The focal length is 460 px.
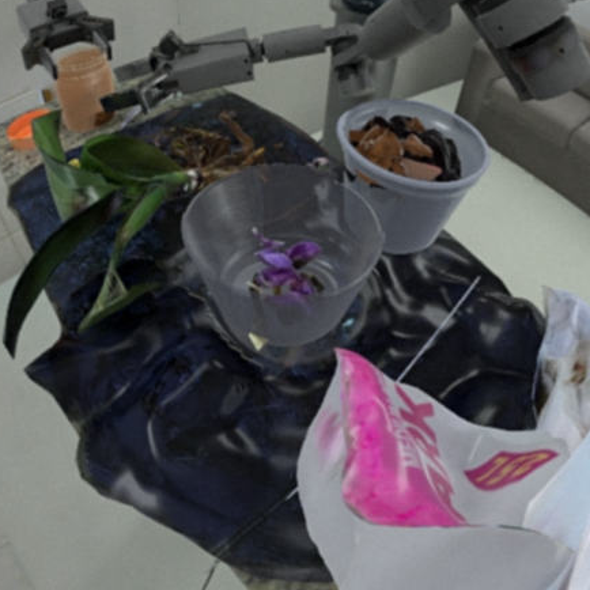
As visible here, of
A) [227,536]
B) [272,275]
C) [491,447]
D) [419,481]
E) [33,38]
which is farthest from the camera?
[33,38]

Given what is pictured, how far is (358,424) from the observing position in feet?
0.51

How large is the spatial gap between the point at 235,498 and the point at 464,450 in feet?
0.49

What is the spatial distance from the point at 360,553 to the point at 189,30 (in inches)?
73.34

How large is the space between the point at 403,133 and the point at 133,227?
265 mm

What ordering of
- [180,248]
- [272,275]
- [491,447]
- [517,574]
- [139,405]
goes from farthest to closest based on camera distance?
[180,248], [272,275], [139,405], [491,447], [517,574]

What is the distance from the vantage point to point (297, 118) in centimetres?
230.8

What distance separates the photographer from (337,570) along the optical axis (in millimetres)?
157

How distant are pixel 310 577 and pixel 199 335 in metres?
0.20

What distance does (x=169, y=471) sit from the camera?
0.28 meters

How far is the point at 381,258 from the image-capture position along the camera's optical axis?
0.43 m

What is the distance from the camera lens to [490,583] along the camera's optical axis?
8.8cm

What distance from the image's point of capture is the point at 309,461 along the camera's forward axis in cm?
17.6

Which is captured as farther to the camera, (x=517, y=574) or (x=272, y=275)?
(x=272, y=275)

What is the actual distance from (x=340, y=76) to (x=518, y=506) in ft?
1.71

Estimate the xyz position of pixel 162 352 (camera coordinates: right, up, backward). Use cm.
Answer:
(-10.5, -4.7, -35.1)

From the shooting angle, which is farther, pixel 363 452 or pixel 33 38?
pixel 33 38

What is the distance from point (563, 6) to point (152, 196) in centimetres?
37.7

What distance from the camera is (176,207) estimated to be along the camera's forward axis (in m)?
0.46

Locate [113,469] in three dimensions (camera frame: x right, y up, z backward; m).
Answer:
(-0.125, -0.121, -0.282)

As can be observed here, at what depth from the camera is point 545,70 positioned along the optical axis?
0.27m

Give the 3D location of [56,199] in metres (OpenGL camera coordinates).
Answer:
(-0.242, 0.095, -0.411)
